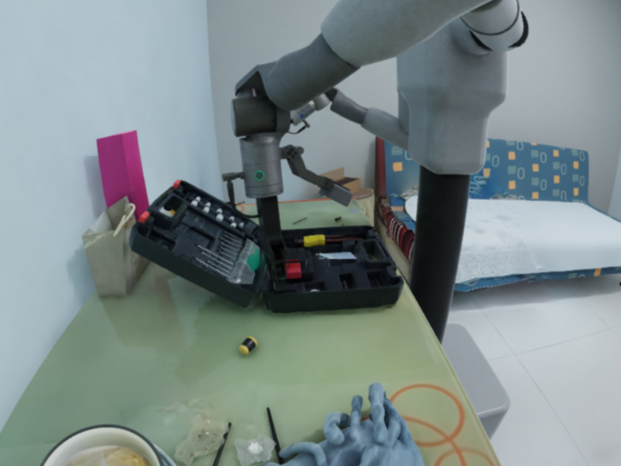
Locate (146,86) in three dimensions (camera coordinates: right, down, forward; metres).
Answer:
(-0.601, -0.550, 1.068)

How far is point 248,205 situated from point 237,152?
122.9 centimetres

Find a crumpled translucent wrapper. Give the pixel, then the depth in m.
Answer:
[209, 434], 0.324 m

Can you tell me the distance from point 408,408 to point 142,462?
0.31m

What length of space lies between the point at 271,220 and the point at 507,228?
1.63m

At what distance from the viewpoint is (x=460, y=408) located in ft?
1.19

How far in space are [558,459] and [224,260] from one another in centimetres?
134.0

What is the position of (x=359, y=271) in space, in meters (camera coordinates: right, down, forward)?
(0.094, 0.075, 0.642)

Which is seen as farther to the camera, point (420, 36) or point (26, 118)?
point (26, 118)

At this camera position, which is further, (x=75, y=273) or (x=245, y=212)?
(x=245, y=212)

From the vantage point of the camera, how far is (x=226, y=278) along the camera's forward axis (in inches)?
23.23

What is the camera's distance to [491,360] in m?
1.35

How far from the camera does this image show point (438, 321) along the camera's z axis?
0.88 metres

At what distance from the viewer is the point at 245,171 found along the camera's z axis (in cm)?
47.1

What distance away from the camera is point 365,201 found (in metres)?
2.03

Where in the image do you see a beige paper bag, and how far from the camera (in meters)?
(113, 245), 0.604 meters

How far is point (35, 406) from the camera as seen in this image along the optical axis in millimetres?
351

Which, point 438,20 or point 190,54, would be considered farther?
point 190,54

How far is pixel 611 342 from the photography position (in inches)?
50.45
